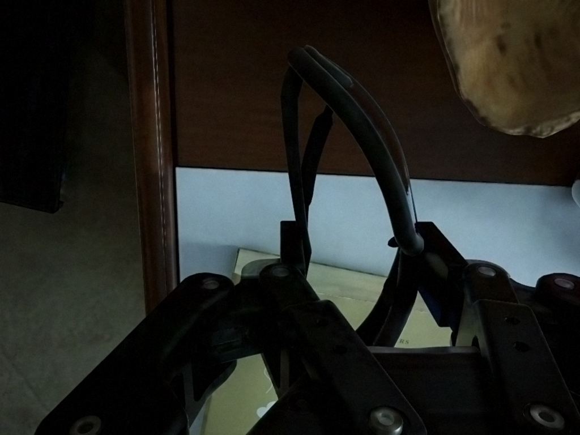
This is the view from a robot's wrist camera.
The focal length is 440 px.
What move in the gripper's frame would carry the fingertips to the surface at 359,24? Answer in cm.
1.1 cm right; 7.8 cm up; 7.5 cm forward.

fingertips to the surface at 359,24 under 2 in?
No.

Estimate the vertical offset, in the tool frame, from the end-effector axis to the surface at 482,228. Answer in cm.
2.6 cm down.

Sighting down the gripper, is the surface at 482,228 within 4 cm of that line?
No.

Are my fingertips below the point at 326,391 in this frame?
No.

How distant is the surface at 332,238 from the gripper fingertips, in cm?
7.9 cm.

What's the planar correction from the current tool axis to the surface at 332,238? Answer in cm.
0.2 cm right; 3.2 cm down.

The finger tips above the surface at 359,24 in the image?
No.

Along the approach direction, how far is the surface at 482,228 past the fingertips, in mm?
70 mm.

